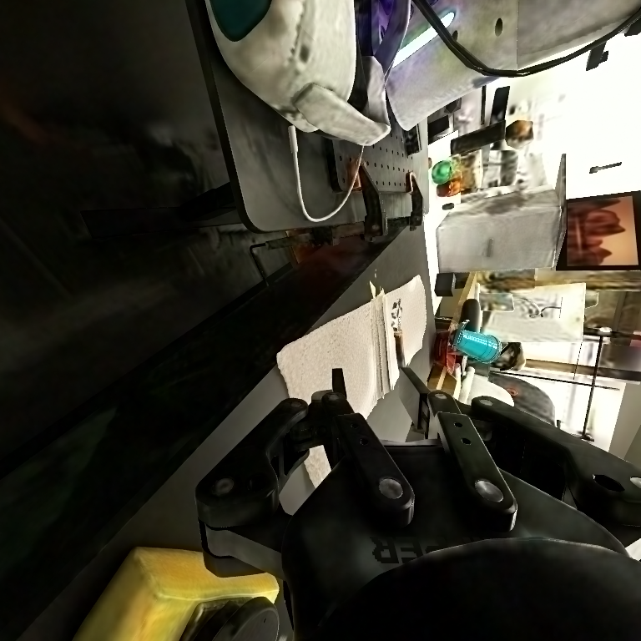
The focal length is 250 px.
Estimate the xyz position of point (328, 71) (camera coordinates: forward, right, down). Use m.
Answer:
(0.192, 0.006, -0.194)

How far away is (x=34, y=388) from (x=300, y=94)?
90.2 cm

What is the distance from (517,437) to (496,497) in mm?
57

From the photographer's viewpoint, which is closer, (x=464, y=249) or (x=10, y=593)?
(x=10, y=593)

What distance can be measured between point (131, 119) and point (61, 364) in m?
0.744

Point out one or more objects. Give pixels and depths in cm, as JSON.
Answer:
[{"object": "blue cups", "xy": [487, 345], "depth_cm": 77.7}, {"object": "rectangular screen", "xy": [589, 222], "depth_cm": 101.7}, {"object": "clamp", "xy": [378, 228], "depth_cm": 35.2}, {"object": "large light grey box", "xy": [461, 237], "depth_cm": 105.7}]

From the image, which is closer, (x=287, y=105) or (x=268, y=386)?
(x=287, y=105)

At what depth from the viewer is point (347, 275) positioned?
0.463 m

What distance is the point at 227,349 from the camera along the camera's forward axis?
36.8 cm

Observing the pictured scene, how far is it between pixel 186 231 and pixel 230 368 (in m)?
0.782

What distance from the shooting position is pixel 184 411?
276 mm

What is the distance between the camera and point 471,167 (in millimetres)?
1180

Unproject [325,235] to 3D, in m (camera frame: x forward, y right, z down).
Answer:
(0.410, 0.008, -0.141)

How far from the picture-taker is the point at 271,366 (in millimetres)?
280

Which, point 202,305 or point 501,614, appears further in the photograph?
point 202,305

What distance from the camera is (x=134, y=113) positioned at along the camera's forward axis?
755 millimetres

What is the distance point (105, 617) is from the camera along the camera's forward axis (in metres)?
0.150

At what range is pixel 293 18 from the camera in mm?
154
